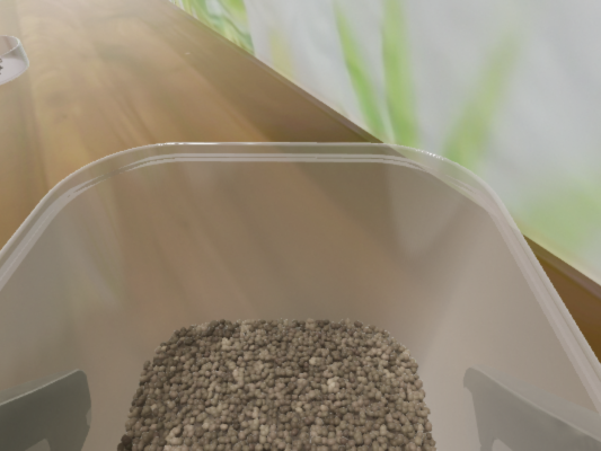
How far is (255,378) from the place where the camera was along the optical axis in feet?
0.368

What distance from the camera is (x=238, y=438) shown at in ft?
0.334

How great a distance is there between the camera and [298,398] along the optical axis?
10.9cm

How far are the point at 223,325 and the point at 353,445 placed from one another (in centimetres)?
5.0

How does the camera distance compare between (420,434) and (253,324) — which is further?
(253,324)

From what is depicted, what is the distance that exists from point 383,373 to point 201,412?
5.0 centimetres

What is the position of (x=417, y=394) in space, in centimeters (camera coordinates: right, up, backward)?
(3.1, -4.5, -10.9)

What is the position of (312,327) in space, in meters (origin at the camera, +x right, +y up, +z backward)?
(0.004, -0.031, -0.125)

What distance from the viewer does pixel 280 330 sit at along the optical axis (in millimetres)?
124

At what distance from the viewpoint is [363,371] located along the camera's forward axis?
11.4 centimetres

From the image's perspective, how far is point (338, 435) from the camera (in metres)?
0.101

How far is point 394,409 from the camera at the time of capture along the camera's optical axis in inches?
4.18

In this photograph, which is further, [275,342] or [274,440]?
[275,342]

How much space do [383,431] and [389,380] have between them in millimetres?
14

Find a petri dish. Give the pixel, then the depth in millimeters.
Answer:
(11,61), 338 millimeters

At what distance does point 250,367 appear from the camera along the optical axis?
0.378 ft

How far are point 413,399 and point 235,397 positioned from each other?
47 millimetres
